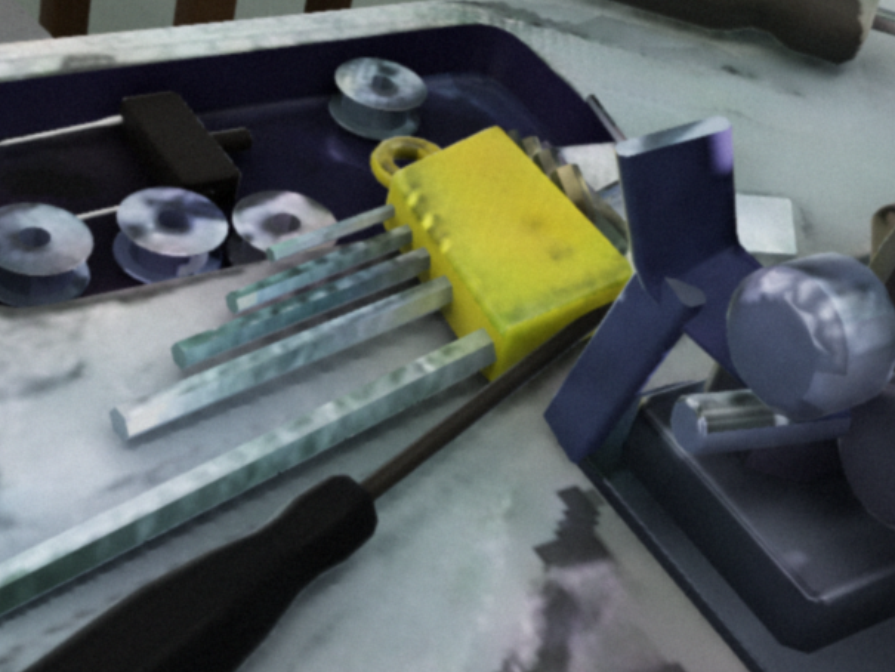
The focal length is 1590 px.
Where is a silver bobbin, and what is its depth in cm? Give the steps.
Pixel: (148, 231)
Endpoints: (121, 230), (220, 243)
Span in the image = √((220 - 121)² + (243 - 230)²) = 100 px
Real span ≈ 1.9 cm
Depth = focal length × real span / span in the image = 1590 × 1.9 / 100 = 30.2 cm
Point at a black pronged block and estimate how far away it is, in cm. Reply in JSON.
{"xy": [198, 168], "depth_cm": 33.2}
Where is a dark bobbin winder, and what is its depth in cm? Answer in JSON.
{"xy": [808, 514], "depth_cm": 26.0}
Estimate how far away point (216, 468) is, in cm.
24.9
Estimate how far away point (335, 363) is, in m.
0.29
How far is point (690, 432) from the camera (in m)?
0.23
